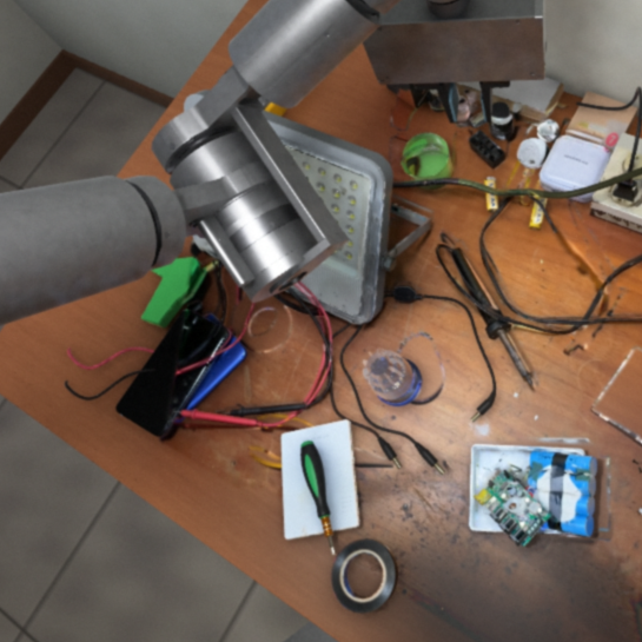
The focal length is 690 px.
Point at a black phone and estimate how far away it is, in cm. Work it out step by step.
Pixel: (197, 351)
Endpoints: (137, 425), (208, 319)
Apparent span = sqrt((208 - 137)**2 + (425 - 319)**2) = 128 px
Actual span ~ 14.4 cm
Distance = focal length * actual span / apparent span = 690 * 14.4 / 128 = 77.6 cm
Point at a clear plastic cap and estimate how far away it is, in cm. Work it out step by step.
Pixel: (390, 376)
Endpoints: (371, 388), (402, 357)
Apparent span = sqrt((402 - 371)**2 + (388 - 357)**2) = 44 px
Actual span ~ 4.7 cm
Distance = focal length * actual span / apparent span = 690 * 4.7 / 44 = 73.7 cm
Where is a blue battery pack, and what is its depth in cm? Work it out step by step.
Pixel: (549, 476)
Endpoints: (526, 490), (593, 495)
Apparent span = sqrt((593 - 526)**2 + (495 - 490)**2) = 67 px
Actual span ~ 6.9 cm
Distance = focal length * actual span / apparent span = 690 * 6.9 / 67 = 71.1 cm
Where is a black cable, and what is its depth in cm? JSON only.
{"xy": [610, 277], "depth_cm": 79.4}
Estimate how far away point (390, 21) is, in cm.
56.4
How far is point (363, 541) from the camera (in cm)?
71.6
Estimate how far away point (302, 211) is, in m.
0.48
